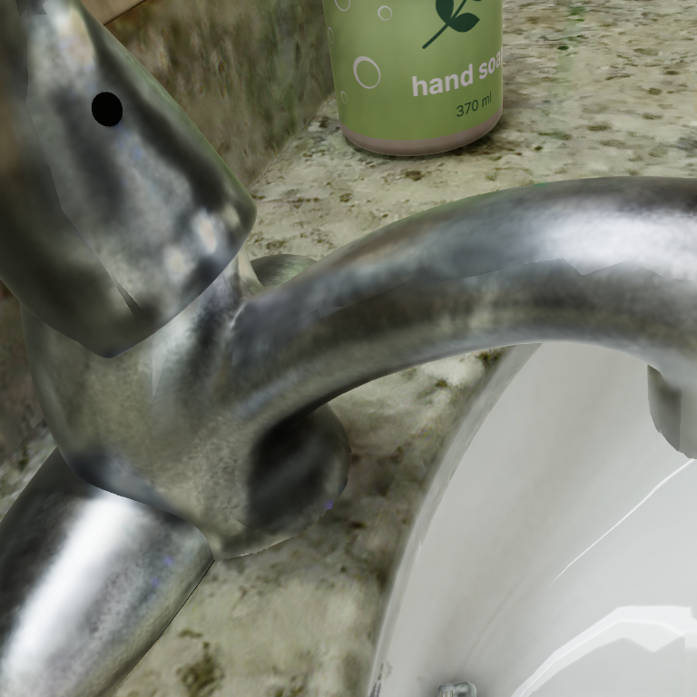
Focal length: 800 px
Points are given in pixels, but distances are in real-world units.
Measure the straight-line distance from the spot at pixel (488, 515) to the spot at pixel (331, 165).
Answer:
around 146 mm
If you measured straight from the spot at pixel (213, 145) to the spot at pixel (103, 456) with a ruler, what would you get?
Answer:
around 152 mm
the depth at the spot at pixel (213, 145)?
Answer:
around 281 mm
